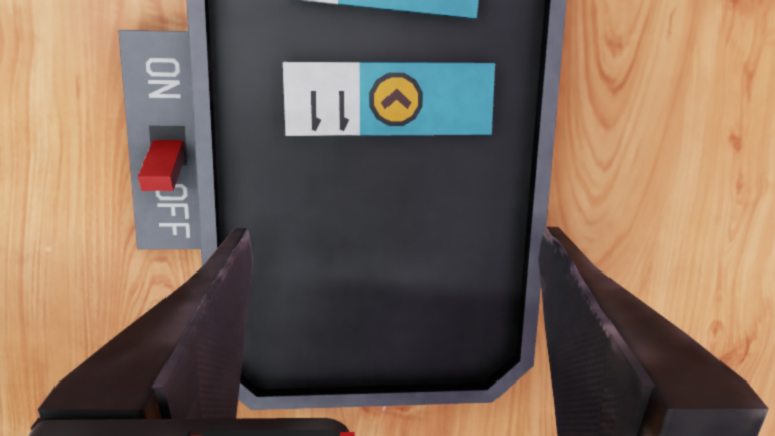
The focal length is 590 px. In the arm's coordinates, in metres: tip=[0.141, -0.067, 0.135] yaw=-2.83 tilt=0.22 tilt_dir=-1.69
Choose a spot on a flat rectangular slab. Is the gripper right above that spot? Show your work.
Flat rectangular slab: pixel (365, 92)
Going straight down, the gripper lands at: (385, 233)
Offset right in the image ≈ -0.007 m
Offset up in the image ≈ 0.053 m
Image right, in the arm's axes = (cos(yaw), sin(yaw)) = (cos(-2.83), sin(-2.83)) = (-0.952, -0.307)
Image up, in the arm's axes = (-sin(yaw), cos(yaw)) = (0.307, -0.952)
Move = offset right × image right + offset up × image up = -0.007 × (-0.952, -0.307) + 0.053 × (0.307, -0.952) = (0.023, -0.048) m
New position = tip + move = (0.141, -0.067) + (0.023, -0.048) = (0.164, -0.115) m
Length of the move = √(0.023² + (-0.048)²) = 0.053 m
Lined up (within 0.02 m)? 0.053 ≥ 0.02, so no
